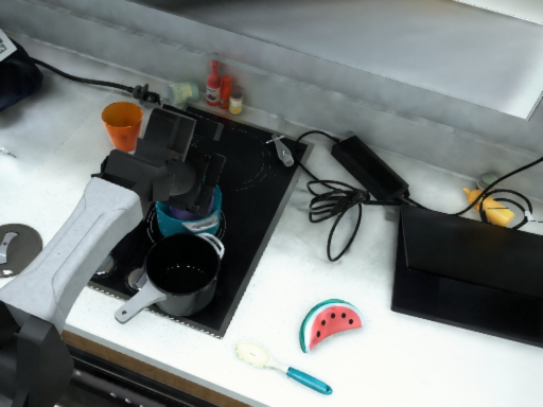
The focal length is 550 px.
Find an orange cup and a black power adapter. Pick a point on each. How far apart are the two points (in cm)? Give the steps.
Orange cup: pixel (126, 118), depth ≈ 111.7 cm
Black power adapter: pixel (384, 180), depth ≈ 109.4 cm
Difference in the image plane ≈ 53.5 cm
Depth difference = 111.7 − 109.4 = 2.3 cm
Distance = √(difference in the image plane² + depth difference²) = √(53.5² + 2.3²) = 53.5 cm
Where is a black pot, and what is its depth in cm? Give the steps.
Location: (190, 280)
Edges: (143, 266), (209, 302)
Size in the image = √((209 − 143)² + (302 − 266)²) = 75 px
True size ≈ 12.1 cm
Distance from the camera = focal length × true size / size in the image = 550 × 12.1 / 75 = 88.7 cm
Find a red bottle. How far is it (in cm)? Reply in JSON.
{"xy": [215, 78], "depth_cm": 118.1}
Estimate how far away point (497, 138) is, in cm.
109.4
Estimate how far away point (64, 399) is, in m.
1.144
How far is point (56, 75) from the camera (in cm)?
124.5
